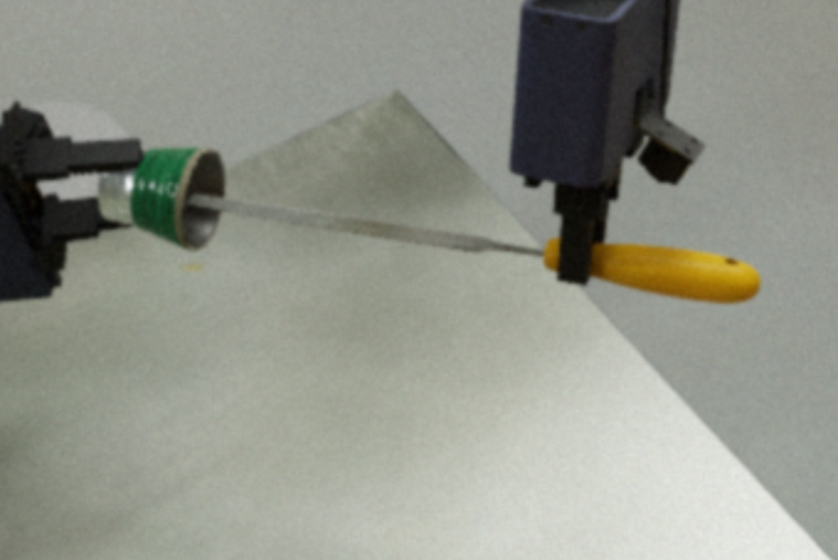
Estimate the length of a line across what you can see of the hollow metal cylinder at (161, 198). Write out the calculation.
Physical size ≈ 5.0 cm
Edge pixels: (161, 148), (161, 239)
Size in pixels = 239 − 148 = 91 px
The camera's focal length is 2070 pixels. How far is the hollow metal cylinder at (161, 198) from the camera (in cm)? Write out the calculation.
Depth = focal length × physical size / size in pixels = 2070 × 5.0 / 91 = 113.7 cm
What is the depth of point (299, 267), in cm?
135.3
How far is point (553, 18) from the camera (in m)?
0.958
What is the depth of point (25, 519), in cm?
122.7
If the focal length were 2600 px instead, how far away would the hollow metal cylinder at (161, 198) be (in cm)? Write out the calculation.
Depth = focal length × physical size / size in pixels = 2600 × 5.0 / 91 = 142.9 cm
